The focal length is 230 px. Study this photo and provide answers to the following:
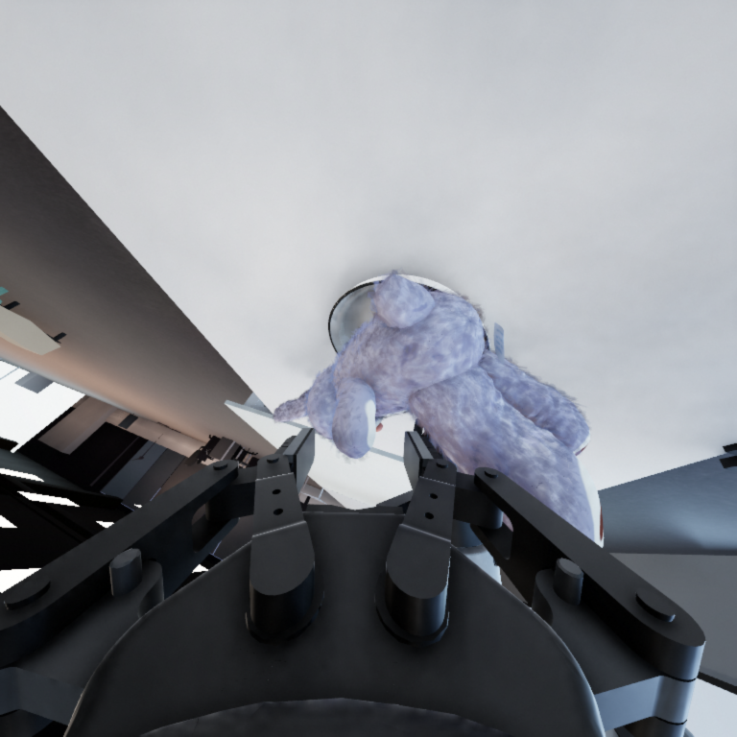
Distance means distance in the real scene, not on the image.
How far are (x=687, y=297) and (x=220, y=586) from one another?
0.993 feet

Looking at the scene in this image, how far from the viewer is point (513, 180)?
0.492 ft

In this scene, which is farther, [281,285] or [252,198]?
[281,285]

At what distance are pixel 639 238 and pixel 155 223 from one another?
46.9cm

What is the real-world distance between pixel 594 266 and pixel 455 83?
0.496 ft

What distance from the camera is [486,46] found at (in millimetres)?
116

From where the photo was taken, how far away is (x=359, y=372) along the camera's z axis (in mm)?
184

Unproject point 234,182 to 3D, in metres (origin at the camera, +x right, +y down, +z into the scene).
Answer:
(-0.124, -0.172, 0.212)

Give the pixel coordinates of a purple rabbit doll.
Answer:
[475, 423]

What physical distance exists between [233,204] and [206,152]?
0.039 metres

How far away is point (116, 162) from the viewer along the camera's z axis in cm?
23.7

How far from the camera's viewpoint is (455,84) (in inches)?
5.06

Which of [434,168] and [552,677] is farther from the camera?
[434,168]

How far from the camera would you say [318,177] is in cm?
18.6

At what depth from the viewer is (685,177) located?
0.414 feet

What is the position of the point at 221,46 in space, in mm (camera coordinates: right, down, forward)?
(-95, -207, 148)

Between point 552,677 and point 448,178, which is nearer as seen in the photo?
point 552,677

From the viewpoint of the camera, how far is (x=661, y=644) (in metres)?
0.042
